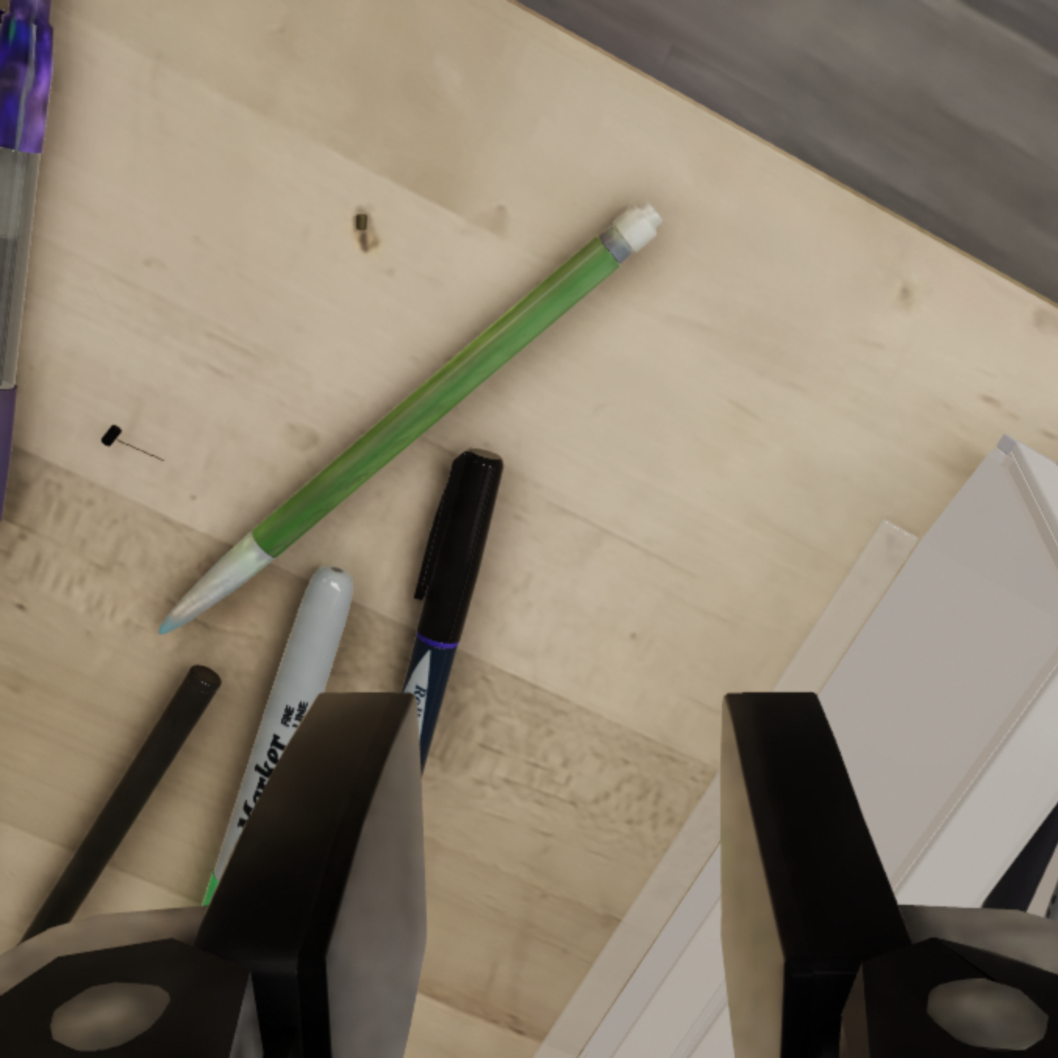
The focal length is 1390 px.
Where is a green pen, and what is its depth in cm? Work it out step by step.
Location: (328, 491)
Opposite edges: (160, 634), (655, 211)
Apparent size = sqrt((655 - 160)^2 + (634 - 211)^2) = 651 px
Actual size ≈ 14.9 cm
Depth = focal length * actual size / apparent size = 1390 * 14.9 / 651 = 31.8 cm
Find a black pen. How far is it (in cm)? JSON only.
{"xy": [78, 869], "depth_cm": 34.3}
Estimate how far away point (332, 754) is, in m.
0.089
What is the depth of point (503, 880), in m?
0.358
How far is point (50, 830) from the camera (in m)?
0.349
